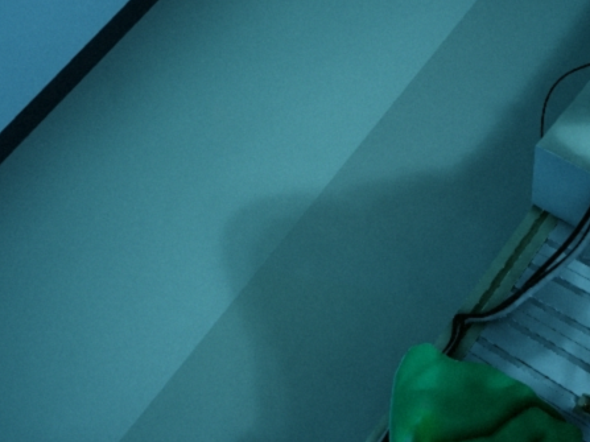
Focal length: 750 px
Input: In the actual world, the surface at x=393, y=99 is how far from the surface at x=161, y=160 (feet)? Just the number.
Output: 2.4
Input: Quick one: depth of the surface at x=555, y=28 (feet)? Just the number.
Output: 7.2
Input: How far into the scene is the surface at x=564, y=86, counting from the camera (feet)? Just the number.
Output: 6.8
Input: What's the camera depth reading for the surface at x=436, y=87 (feet)? Just the number.
Output: 7.2
Input: Calculate the distance from the surface at x=436, y=87 to the surface at x=564, y=86. Answer in feet. Just the number.
Output: 1.2
